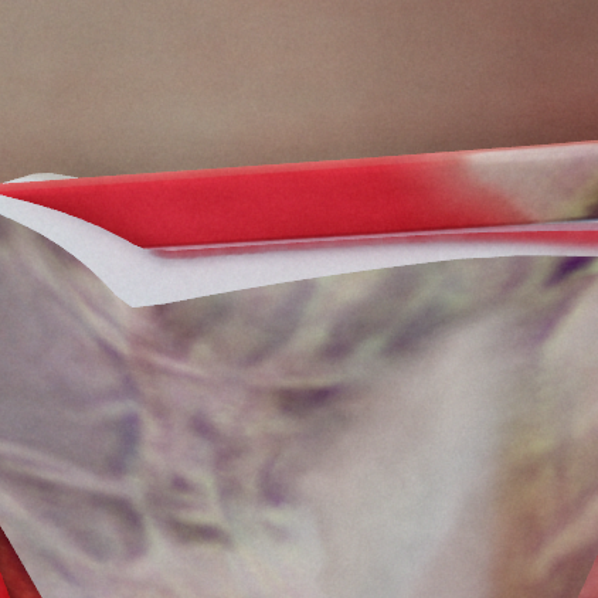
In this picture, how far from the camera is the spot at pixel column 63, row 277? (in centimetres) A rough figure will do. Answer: Looking through the camera, the spot at pixel column 63, row 277 is about 16cm away.
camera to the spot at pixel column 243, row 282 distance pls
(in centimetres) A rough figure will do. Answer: The spot at pixel column 243, row 282 has a depth from the camera of 15cm.
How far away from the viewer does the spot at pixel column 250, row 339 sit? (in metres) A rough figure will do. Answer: The estimated depth of the spot at pixel column 250, row 339 from the camera is 0.15m.
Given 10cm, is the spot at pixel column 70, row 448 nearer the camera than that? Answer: Nope.
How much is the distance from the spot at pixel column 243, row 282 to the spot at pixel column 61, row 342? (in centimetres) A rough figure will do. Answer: Measured in 3D, the distance from the spot at pixel column 243, row 282 to the spot at pixel column 61, row 342 is 4cm.
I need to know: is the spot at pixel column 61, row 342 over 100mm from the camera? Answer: Yep.
